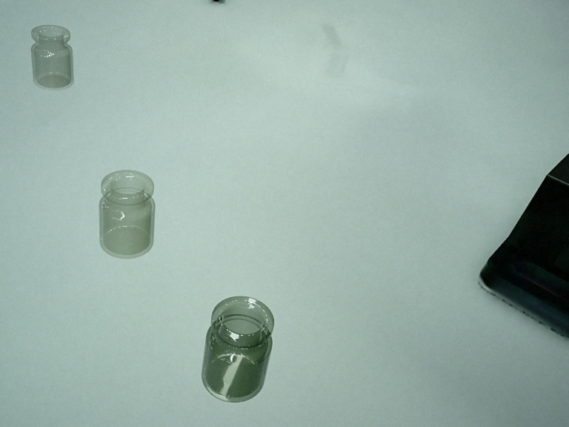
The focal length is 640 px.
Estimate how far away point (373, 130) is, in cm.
37.2
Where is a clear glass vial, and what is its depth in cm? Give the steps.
Position in the image: (116, 236)
Edge pixels: (127, 169), (127, 258)
Size in pixels = 258 − 169 = 89 px
Actual size ≈ 3.5 cm
Depth = focal length × actual size / size in pixels = 640 × 3.5 / 89 = 25.2 cm
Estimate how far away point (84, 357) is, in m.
0.211
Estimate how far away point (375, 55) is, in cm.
46.6
